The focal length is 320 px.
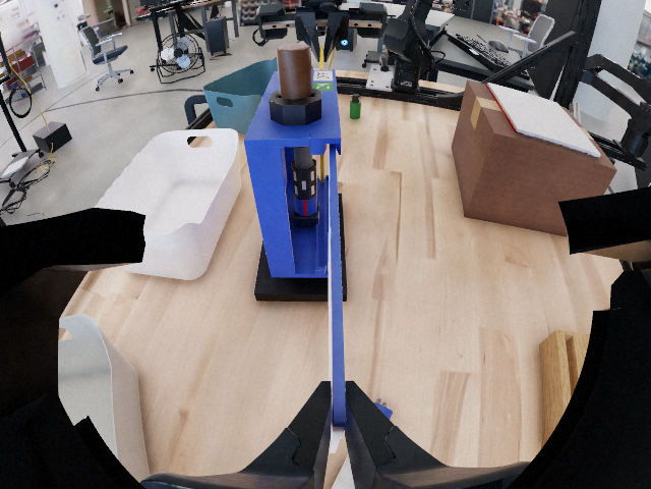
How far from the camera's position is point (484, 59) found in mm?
773

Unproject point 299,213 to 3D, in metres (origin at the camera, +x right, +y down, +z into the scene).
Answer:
(-0.025, -0.030, 0.309)

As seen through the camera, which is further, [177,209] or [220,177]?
[220,177]

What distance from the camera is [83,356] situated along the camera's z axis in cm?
22.6

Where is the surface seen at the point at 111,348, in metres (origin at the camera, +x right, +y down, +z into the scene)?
(-0.168, 0.082, 0.202)

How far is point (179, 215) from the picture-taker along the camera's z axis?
39.0 cm

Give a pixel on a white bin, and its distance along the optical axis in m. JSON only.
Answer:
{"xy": [160, 177], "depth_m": 0.400}

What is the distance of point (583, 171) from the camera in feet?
0.949

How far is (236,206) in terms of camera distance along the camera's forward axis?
403 millimetres

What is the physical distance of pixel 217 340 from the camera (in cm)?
27.9

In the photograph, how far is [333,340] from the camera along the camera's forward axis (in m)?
0.107

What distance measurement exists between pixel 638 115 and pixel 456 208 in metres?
0.650

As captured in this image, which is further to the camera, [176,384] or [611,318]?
[176,384]

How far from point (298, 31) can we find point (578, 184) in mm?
435

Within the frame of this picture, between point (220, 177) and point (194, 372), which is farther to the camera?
point (220, 177)

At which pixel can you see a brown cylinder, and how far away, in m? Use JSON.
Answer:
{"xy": [293, 57], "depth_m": 0.165}

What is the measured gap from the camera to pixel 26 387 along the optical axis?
0.011 m

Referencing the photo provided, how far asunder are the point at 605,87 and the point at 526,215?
2.083 ft

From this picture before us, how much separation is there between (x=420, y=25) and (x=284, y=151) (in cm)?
44.0

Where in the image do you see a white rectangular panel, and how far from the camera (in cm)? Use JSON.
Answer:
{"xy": [522, 111], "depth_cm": 32.8}
